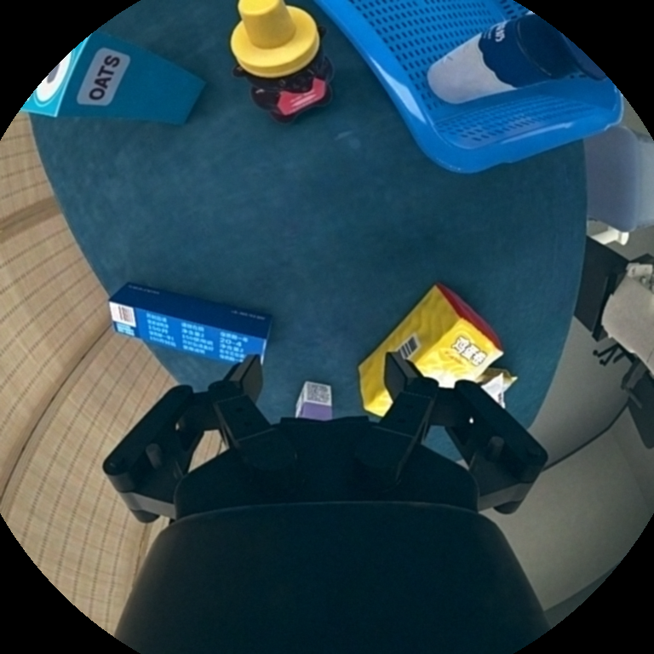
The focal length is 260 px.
the long blue box at 174,329 or the point at 289,612 nearer camera: the point at 289,612
the point at 473,391 distance to camera: 0.095 meters
range to the point at 461,443: 0.091 meters
